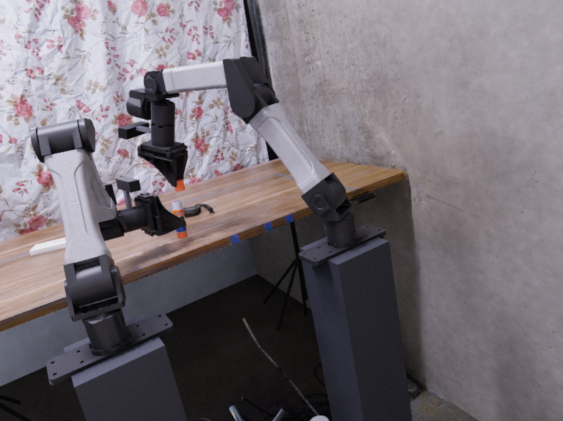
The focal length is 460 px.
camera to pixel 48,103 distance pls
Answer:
156 centimetres
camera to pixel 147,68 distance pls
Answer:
172 centimetres
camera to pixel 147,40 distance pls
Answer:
171 centimetres
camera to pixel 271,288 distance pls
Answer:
278 centimetres
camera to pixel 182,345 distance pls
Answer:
237 centimetres
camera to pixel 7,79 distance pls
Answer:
147 centimetres
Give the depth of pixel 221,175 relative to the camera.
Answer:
193 centimetres
